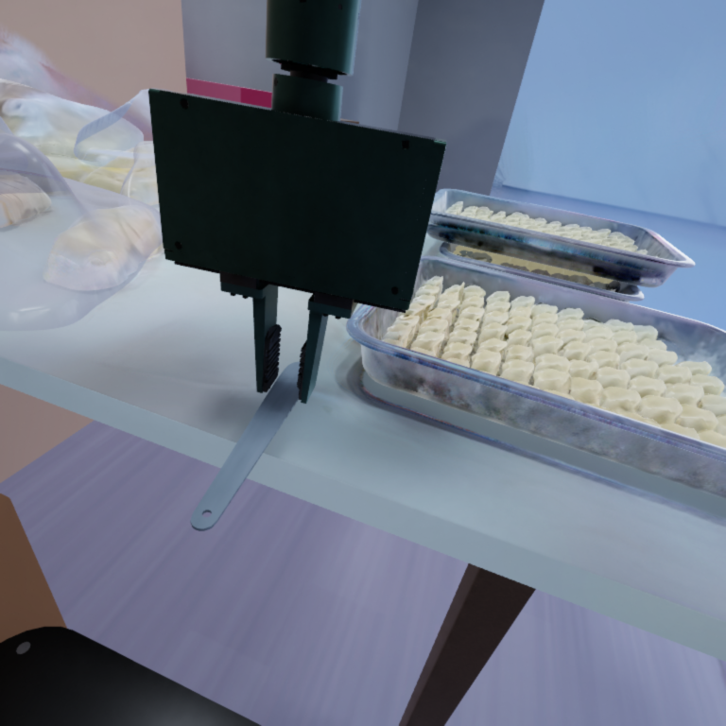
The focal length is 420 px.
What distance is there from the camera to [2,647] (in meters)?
0.451

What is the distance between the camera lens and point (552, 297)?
52.9cm

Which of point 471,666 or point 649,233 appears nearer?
point 471,666

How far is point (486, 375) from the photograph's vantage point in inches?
12.20

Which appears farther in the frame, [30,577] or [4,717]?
[30,577]

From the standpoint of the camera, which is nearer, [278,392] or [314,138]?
[314,138]

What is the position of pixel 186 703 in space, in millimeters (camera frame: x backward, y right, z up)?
(-432, -183, -355)

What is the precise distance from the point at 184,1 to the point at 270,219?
1.795 meters

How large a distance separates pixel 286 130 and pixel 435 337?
24.1 cm

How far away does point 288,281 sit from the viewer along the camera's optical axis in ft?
0.796

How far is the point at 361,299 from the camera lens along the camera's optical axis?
0.789ft

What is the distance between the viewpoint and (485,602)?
410mm

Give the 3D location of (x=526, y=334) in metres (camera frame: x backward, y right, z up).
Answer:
(-0.437, 0.172, 0.030)

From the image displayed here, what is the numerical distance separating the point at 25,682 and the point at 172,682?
146 millimetres

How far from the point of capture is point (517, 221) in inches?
29.82

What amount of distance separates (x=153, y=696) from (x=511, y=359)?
0.504 m

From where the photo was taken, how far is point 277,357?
12.02 inches

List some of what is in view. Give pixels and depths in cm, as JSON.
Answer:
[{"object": "grey filling spatula", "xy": [280, 408], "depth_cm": 29.2}, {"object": "raw dumpling", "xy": [688, 398], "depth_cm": 36.7}]
